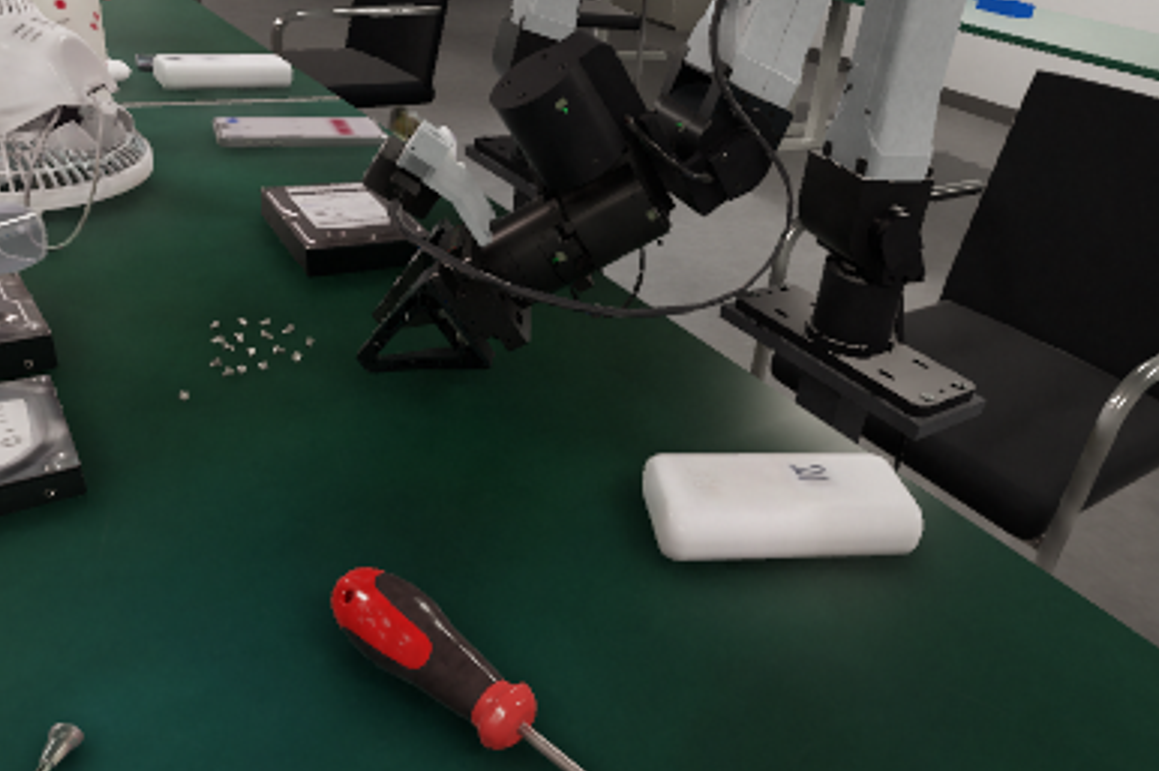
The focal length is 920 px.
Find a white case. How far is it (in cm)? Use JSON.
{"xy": [728, 496], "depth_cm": 48.5}
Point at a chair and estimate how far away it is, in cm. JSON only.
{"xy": [1076, 235], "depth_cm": 144.6}
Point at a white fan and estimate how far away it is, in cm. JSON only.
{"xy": [25, 73], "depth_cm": 73.4}
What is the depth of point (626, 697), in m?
0.398
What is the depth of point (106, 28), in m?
1.365
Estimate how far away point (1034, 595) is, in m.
0.494
